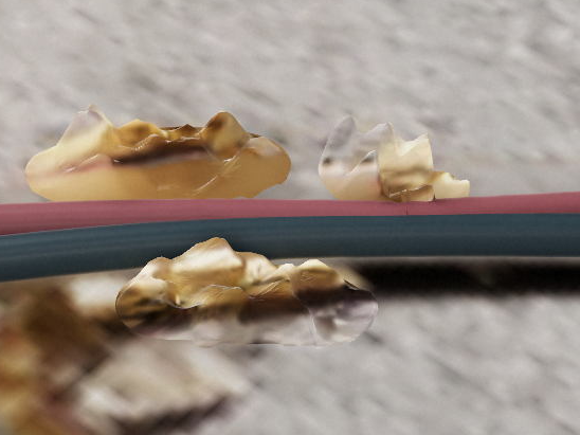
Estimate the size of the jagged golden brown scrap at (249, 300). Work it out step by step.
Actual size ≈ 7.2 cm
Edge pixels: (135, 277), (371, 325)
Size in the image = √((371 - 135)² + (325 - 277)²) = 241 px
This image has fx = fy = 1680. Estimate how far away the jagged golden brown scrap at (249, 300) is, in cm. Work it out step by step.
Distance from the camera = focal length × actual size / size in the image = 1680 × 7.2 / 241 = 50.2 cm
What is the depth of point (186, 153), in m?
0.542
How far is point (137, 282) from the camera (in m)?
0.504
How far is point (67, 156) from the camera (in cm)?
53.9
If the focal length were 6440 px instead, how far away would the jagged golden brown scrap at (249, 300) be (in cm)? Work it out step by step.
Distance from the camera = focal length × actual size / size in the image = 6440 × 7.2 / 241 = 192.4 cm
